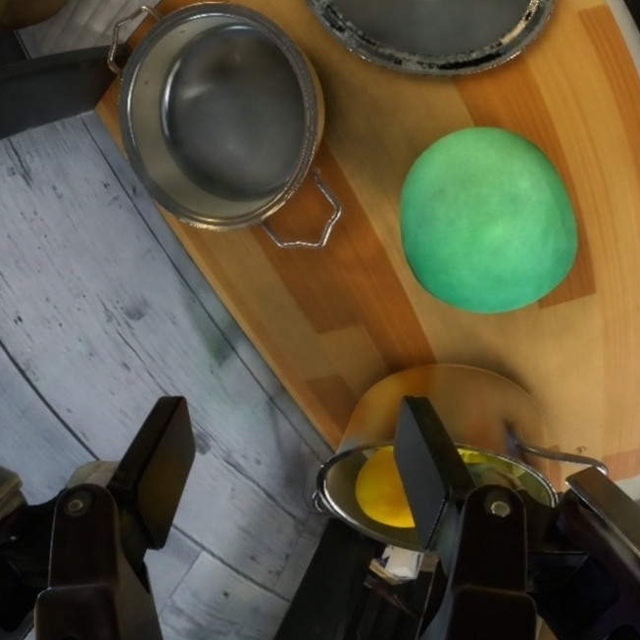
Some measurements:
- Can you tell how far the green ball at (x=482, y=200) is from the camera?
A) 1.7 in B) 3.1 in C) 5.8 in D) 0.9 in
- B
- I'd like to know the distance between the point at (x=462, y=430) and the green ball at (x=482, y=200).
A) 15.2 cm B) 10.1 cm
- B
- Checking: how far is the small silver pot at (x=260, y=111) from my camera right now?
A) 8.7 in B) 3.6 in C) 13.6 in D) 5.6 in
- D
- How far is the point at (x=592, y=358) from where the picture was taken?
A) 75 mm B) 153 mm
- B
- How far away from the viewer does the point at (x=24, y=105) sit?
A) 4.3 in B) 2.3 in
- A
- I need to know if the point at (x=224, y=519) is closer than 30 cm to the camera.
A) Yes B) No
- A
